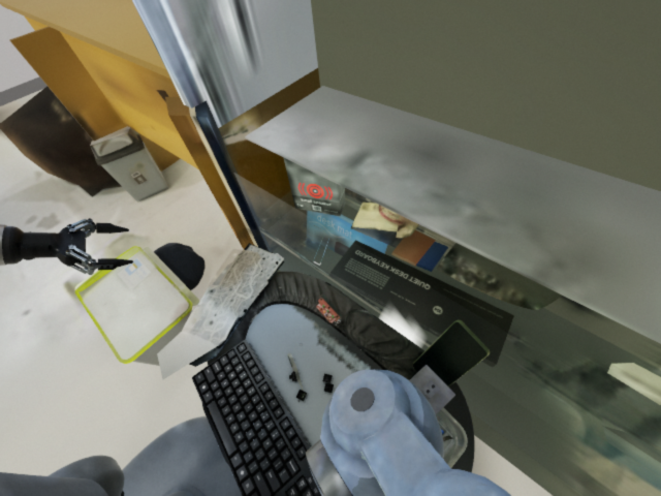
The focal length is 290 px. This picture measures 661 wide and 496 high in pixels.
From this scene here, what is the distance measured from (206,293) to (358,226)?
1.537ft

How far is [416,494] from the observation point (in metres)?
0.158

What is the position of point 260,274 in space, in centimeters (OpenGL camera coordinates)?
(-18.3, -6.9, -76.7)

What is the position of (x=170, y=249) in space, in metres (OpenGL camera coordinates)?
(-0.707, -0.007, -1.292)

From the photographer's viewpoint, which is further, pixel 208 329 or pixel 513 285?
pixel 513 285

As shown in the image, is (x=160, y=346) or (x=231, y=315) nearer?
(x=231, y=315)

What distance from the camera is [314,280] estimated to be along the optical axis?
753 millimetres

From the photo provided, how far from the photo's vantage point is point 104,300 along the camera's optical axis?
1.074 metres

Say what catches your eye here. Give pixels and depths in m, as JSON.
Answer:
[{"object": "grey trash bin", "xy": [118, 157], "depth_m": 1.469}, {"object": "patterned membrane sheet", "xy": [218, 307], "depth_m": 0.717}, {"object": "phone", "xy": [450, 351], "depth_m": 0.530}, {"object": "dark wrinkled fabric", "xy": [303, 295], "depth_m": 0.732}]

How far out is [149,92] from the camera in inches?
40.15

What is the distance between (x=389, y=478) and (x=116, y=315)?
117.5cm

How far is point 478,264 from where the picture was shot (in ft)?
2.554

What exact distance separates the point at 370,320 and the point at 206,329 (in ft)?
1.266

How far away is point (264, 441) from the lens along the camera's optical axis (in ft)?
1.782

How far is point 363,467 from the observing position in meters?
0.197

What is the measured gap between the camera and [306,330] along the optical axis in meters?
0.682

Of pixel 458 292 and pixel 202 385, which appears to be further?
pixel 458 292

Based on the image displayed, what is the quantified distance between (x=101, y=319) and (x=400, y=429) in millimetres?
1200
